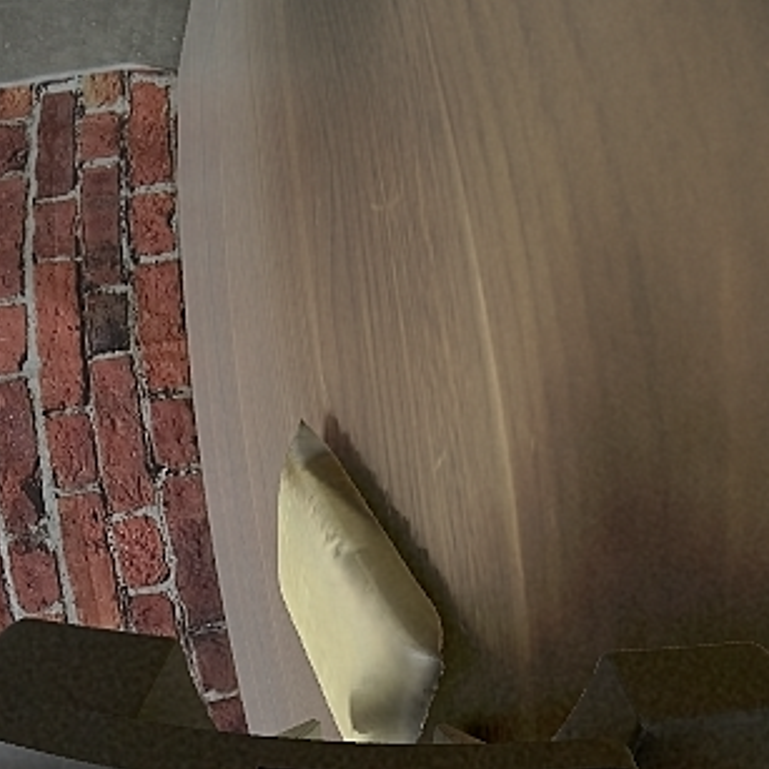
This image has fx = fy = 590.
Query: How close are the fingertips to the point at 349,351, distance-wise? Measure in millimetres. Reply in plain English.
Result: Right now, the point at 349,351 is 115 millimetres from the gripper tips.
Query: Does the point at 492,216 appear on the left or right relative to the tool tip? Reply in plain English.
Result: Aligning the TCP with the point at 492,216 requires a shift to the right.
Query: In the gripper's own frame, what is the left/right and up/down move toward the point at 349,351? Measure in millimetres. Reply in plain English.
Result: The in-plane displacement from the gripper axis to the point at 349,351 amounts to 10 millimetres to the left and 88 millimetres up.
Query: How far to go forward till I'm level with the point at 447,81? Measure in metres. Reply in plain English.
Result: Only counting the approach direction, the point at 447,81 is forward of the fingertip plane by 0.027 metres.
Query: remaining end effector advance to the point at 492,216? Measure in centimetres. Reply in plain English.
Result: The remaining forward travel before the fingers are even with the point at 492,216 is 0.8 centimetres.
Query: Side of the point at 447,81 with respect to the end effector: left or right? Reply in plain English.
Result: The lateral correction needed for the point at 447,81 is to the right.
